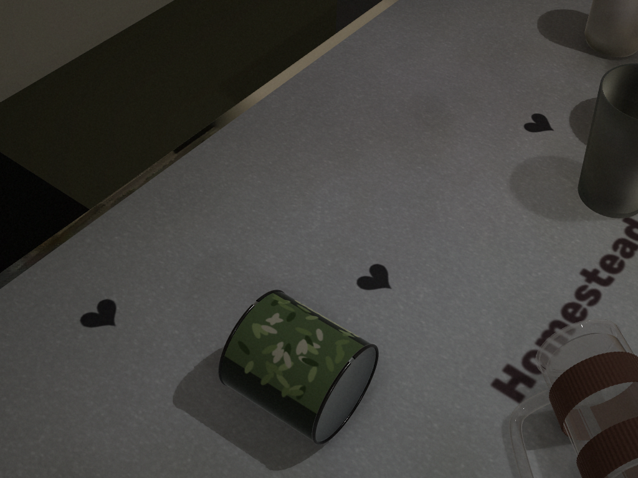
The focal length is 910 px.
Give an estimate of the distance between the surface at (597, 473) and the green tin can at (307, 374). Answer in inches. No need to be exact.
Around 7 inches, point to point.
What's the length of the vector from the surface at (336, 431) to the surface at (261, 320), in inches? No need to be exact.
Just about 4 inches.
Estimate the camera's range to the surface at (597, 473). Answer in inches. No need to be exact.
Estimated at 21 inches.
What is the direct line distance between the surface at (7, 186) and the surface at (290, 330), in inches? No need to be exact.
It comes to 39 inches.
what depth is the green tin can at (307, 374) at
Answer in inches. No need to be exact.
Looks like 22 inches.
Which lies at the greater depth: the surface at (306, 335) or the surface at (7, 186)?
I think the surface at (7, 186).
